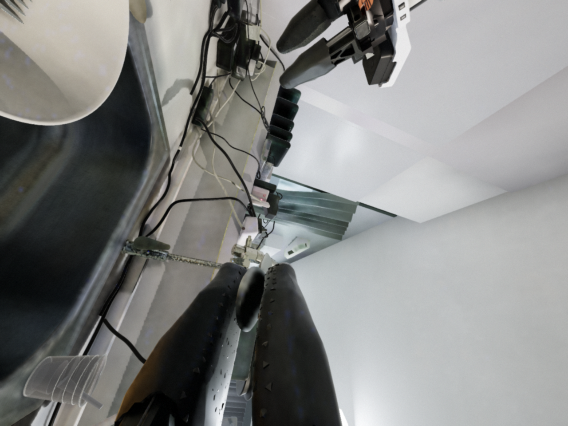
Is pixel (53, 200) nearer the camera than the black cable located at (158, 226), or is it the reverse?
pixel (53, 200)

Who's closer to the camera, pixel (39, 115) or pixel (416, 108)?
pixel (39, 115)

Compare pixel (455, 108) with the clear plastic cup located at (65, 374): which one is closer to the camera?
clear plastic cup located at (65, 374)

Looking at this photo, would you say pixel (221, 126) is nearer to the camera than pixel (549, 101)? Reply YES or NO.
YES

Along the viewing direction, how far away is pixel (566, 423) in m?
1.053

